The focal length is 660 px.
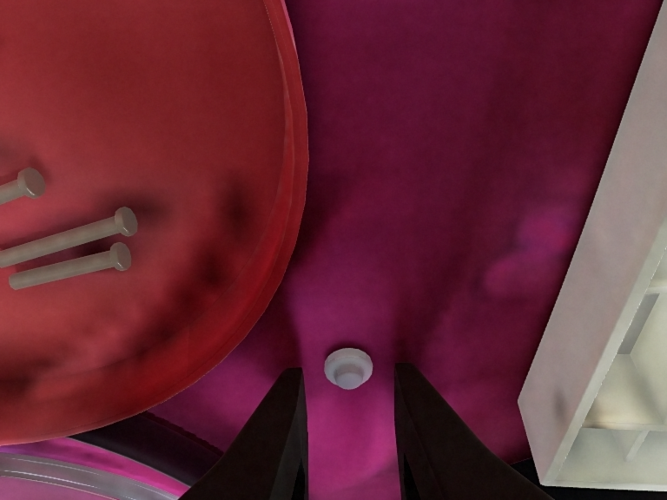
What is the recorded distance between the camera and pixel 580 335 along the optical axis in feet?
0.318

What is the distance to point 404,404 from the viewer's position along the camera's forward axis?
0.093 metres

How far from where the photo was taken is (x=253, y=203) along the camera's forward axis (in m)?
0.090

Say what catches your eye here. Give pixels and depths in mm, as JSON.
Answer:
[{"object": "metal fastener", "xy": [94, 231], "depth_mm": 88}, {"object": "small white knob", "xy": [340, 362], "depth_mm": 111}]

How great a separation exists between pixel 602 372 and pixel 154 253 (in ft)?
0.216

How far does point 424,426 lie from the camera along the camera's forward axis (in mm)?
83

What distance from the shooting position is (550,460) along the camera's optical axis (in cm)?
10.5

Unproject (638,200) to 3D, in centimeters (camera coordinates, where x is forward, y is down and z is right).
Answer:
(8.2, -0.6, 3.8)

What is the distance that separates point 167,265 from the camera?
0.096 metres

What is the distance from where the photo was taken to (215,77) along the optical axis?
0.079m

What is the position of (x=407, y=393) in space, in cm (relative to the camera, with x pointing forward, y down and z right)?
(9.5, 2.1, 1.1)

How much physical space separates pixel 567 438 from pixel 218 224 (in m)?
0.062

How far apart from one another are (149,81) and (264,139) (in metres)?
0.015

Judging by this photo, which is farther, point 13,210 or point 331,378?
point 331,378

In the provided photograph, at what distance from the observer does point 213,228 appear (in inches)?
3.64

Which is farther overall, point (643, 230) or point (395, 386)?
point (395, 386)

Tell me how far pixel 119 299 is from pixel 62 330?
0.039 ft
